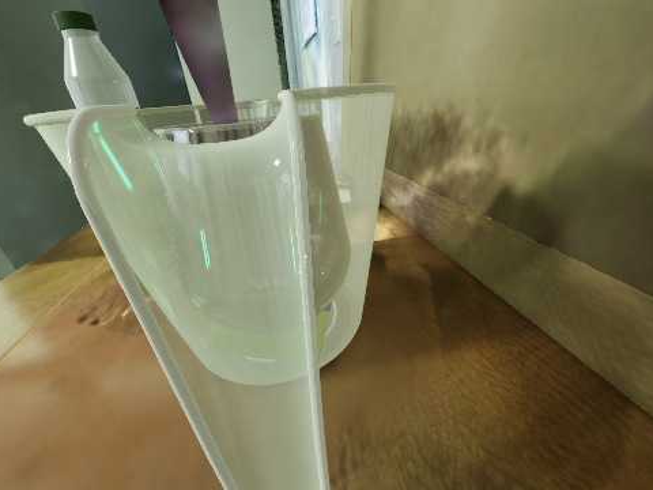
(1) Work out which of the surface at (x=502, y=300) and the plastic measuring jug at (x=226, y=272) is closer to the camera.
1: the surface at (x=502, y=300)
2: the plastic measuring jug at (x=226, y=272)
Solution: 2
(2) Work out which of the surface at (x=72, y=373) and the surface at (x=41, y=437) is closer to the camera.
1: the surface at (x=41, y=437)
2: the surface at (x=72, y=373)
Solution: 1
(3) Work out which of the surface at (x=446, y=15) and the surface at (x=8, y=411) is closer to the camera.
1: the surface at (x=8, y=411)
2: the surface at (x=446, y=15)
Solution: 1
(4) Measure the surface at (x=446, y=15) to the plastic measuring jug at (x=226, y=272), straight line.
1: 12.2 centimeters
2: 3.0 centimeters
3: 24.7 centimeters
4: 6.0 centimeters
Solution: 3
(5) Based on this photo, what's the distance between the surface at (x=593, y=351) and the surface at (x=67, y=384)?
1: 63.7 centimeters
2: 16.4 centimeters
3: 25.7 centimeters
4: 40.5 centimeters
Solution: 3
(6) how far is the surface at (x=502, y=300) from the surface at (x=8, y=411) in real life
1: 27.2 centimeters
2: 9.8 centimeters
3: 13.7 centimeters
4: 19.3 centimeters
Solution: 1
(7) Give me the depth of the surface at (x=593, y=351).
1: 3.4 centimeters
2: 23.7 centimeters
3: 12.4 centimeters
4: 6.5 centimeters
Solution: 3
(8) what depth is the surface at (x=67, y=384) at
1: 13.8 centimeters
2: 9.1 centimeters
Solution: 1
